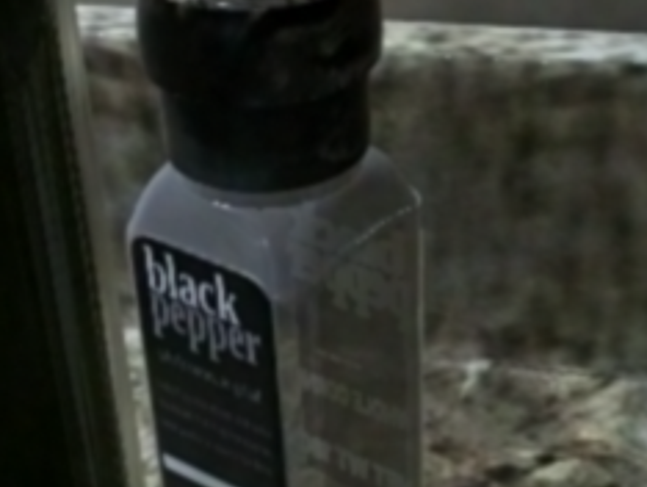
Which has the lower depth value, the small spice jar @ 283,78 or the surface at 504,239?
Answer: The small spice jar @ 283,78, I think.
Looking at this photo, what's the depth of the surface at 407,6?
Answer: It's roughly 44.6 cm from the lens.
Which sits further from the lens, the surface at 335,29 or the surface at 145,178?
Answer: It's the surface at 145,178.
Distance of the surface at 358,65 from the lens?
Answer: Maybe 31.7 cm.
